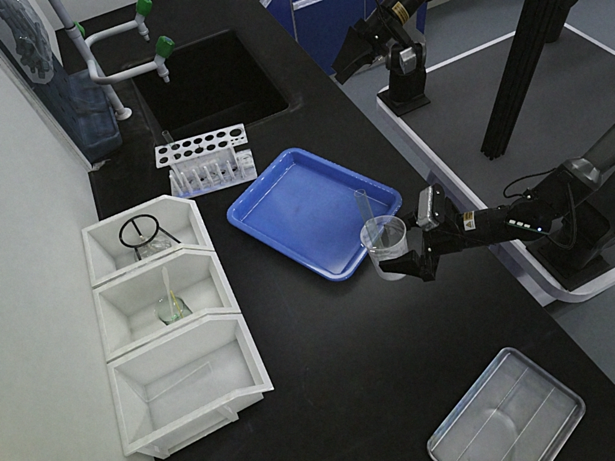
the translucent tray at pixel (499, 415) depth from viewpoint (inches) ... 27.8
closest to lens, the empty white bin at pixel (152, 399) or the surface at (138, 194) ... empty white bin at pixel (152, 399)
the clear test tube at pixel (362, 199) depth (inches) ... 26.5
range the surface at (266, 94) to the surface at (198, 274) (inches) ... 34.0
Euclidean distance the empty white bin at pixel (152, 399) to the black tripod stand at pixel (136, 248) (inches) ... 11.5
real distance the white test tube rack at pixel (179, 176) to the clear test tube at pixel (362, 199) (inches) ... 22.9
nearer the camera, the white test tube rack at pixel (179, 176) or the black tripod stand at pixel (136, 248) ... black tripod stand
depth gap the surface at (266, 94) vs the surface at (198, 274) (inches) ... 24.5
